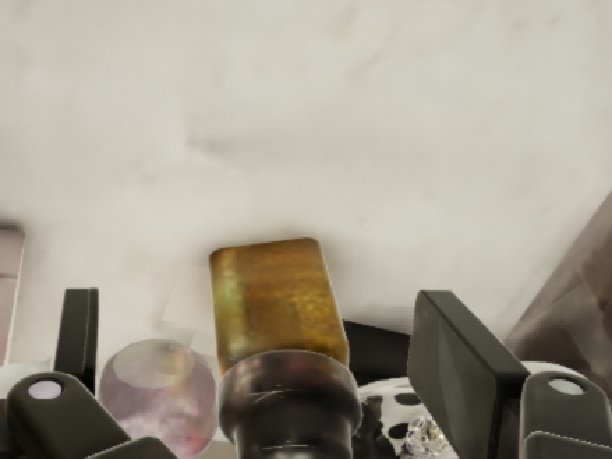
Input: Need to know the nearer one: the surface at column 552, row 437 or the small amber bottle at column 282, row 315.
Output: The surface at column 552, row 437
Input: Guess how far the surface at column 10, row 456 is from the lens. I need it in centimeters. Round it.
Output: ~11 cm
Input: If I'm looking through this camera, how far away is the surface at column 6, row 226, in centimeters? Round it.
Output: ~26 cm
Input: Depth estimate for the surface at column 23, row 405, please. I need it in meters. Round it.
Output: ~0.11 m
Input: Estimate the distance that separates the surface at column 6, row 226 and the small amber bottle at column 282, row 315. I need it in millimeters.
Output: ~101 mm
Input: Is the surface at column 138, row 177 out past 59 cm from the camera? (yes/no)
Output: No
